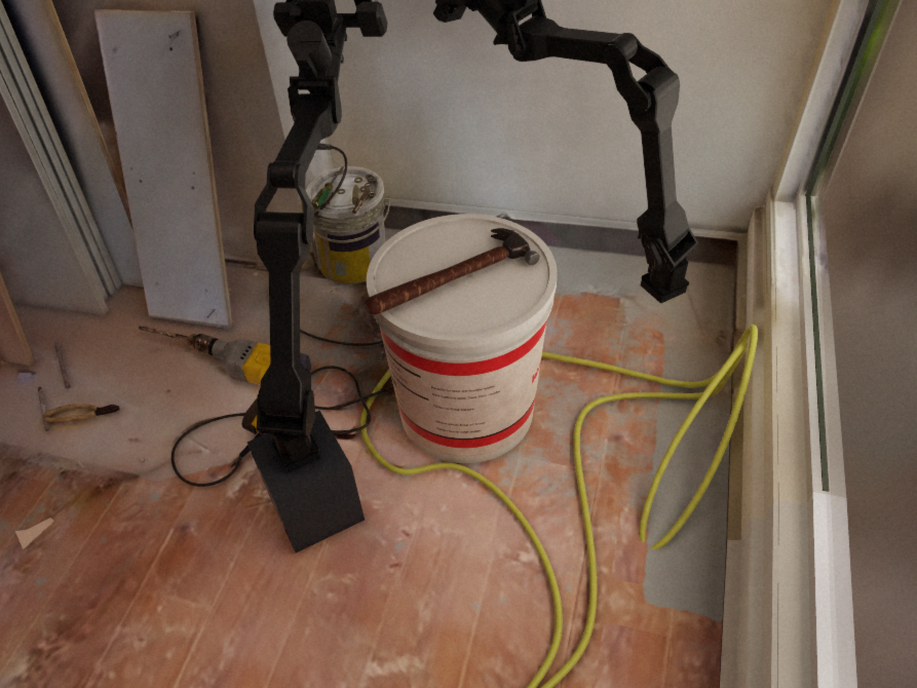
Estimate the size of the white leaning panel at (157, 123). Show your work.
Real span ≈ 65.6 cm
Opposite edges: (144, 10), (182, 321)
Span in the image = √((182 − 144)² + (321 − 10)²) = 313 px
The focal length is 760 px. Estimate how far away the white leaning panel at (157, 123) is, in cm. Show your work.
Depth = focal length × real span / span in the image = 760 × 65.6 / 313 = 159.3 cm
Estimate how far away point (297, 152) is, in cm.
115.2
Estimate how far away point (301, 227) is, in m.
1.13
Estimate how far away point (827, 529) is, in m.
1.04
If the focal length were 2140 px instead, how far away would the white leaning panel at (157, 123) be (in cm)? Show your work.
Depth = focal length × real span / span in the image = 2140 × 65.6 / 313 = 448.5 cm
